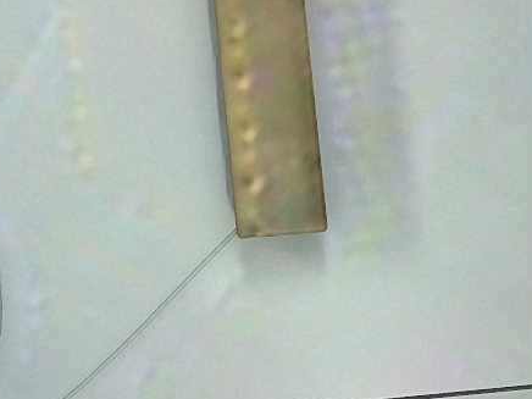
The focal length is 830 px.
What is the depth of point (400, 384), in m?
0.29
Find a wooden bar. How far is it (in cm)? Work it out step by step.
Pixel: (277, 187)
Endpoints: (217, 31), (307, 22)
Size in pixels = sqrt((307 - 217)**2 + (31 - 22)**2) = 90 px
Real size ~ 3.0 cm
Depth = focal length * real size / size in pixels = 830 * 3.0 / 90 = 27.7 cm
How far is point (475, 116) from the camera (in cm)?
29.3
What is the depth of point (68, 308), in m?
0.31
